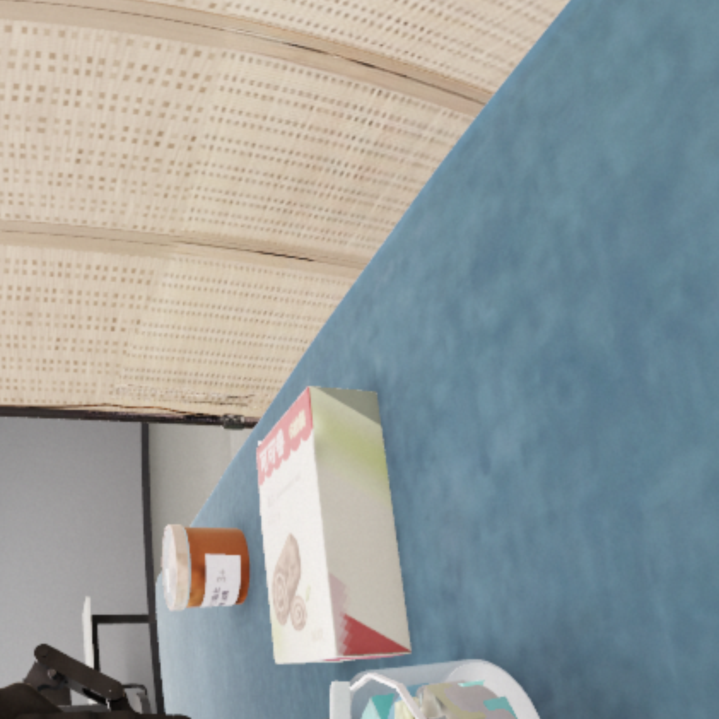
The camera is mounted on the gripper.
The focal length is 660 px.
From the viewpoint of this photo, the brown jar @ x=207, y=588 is 57.5 cm away.
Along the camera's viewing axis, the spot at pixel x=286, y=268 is 126.3 cm out.
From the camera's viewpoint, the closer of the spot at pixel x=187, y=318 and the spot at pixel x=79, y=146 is the spot at pixel x=79, y=146.
